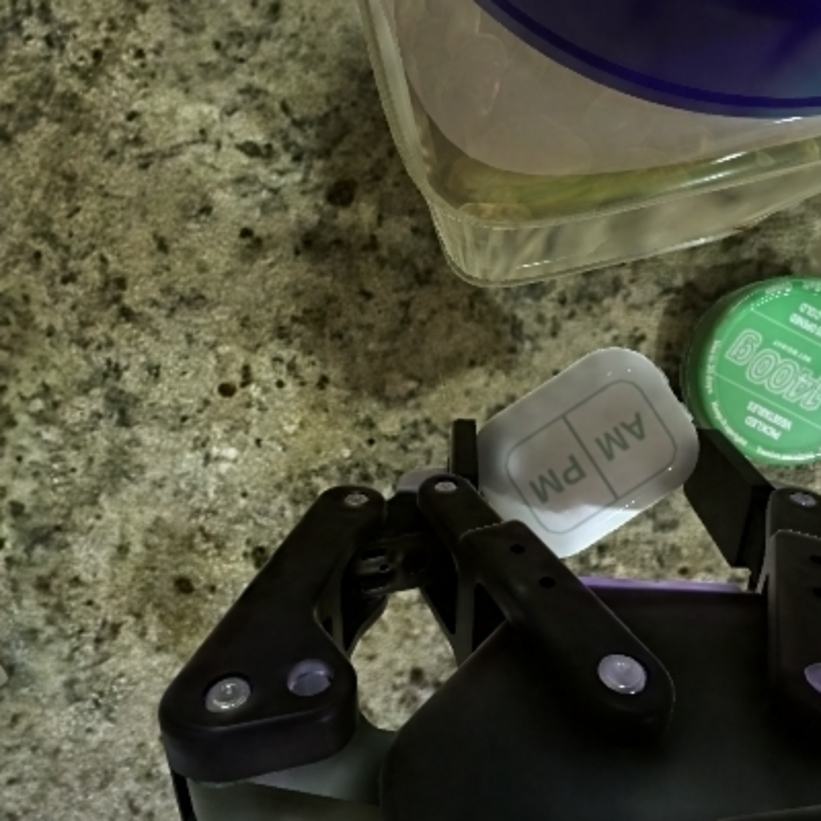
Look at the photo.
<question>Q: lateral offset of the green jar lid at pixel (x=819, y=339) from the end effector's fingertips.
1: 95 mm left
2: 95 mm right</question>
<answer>2</answer>
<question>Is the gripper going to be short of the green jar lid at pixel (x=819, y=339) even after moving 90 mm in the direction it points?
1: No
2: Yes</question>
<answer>1</answer>
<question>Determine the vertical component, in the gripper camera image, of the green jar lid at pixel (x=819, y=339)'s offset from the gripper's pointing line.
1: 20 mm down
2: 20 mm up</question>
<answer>2</answer>
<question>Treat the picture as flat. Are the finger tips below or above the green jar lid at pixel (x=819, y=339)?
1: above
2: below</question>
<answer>2</answer>
